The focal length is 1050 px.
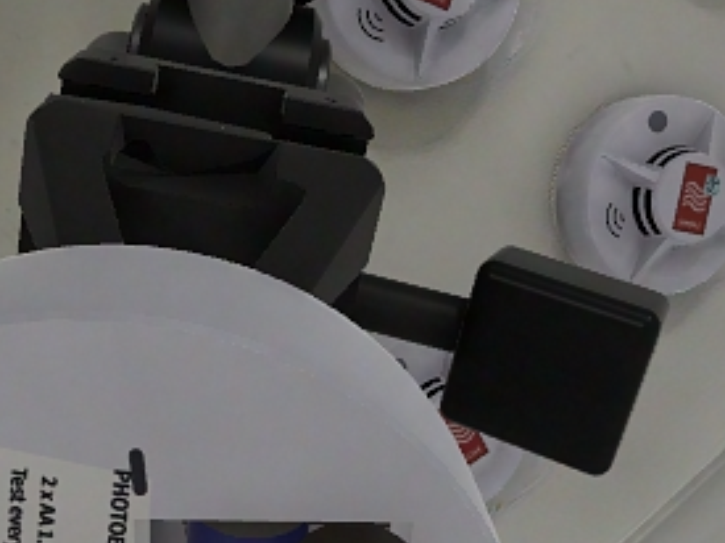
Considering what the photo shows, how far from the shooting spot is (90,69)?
20.7cm

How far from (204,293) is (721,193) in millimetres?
442

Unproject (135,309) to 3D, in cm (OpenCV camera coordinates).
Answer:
(-2.2, 0.4, 10.2)

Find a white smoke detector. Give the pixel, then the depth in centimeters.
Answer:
(657, 220), 50.0 centimeters

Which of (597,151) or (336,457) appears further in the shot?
(597,151)

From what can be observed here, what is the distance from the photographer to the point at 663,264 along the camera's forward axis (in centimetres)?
52.1

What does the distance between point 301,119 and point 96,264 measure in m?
0.11

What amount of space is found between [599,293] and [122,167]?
0.11 m

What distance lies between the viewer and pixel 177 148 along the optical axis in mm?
194

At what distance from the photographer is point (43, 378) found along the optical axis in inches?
3.99

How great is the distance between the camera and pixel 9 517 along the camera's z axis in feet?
0.35

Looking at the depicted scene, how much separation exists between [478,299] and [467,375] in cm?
1.9

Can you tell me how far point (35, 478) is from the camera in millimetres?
105

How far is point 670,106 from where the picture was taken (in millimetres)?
513

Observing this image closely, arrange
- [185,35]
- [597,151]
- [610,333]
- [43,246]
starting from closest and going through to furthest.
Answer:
[43,246], [610,333], [185,35], [597,151]

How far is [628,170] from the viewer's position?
0.50 m

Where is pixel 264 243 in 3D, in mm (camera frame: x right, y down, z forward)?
(-18, -5, 192)

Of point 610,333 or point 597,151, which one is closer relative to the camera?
point 610,333
